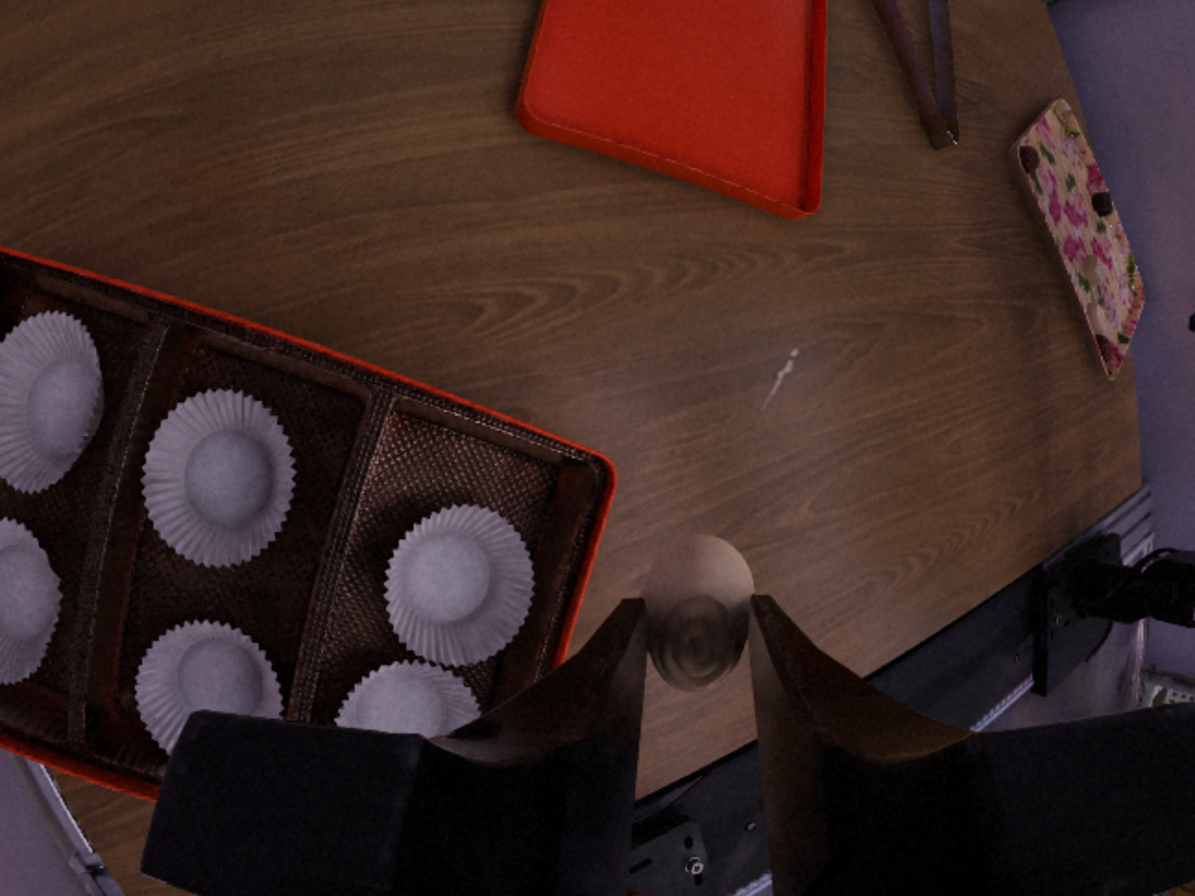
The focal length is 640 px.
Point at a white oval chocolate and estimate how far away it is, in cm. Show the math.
Pixel: (693, 647)
Edge pixels: (646, 620), (747, 606)
Apparent size = sqrt((747 - 646)**2 + (620 - 606)**2) = 102 px
Real size ~ 2.2 cm
Distance = focal length * real size / apparent size = 640 * 2.2 / 102 = 13.8 cm
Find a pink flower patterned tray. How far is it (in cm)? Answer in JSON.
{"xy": [1066, 204], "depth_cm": 55.7}
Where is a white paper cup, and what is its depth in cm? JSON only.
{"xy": [13, 592], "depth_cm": 19.0}
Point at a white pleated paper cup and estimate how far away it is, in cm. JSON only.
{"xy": [204, 449], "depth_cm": 23.8}
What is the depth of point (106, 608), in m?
0.20
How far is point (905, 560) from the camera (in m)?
0.47
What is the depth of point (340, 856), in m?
0.03
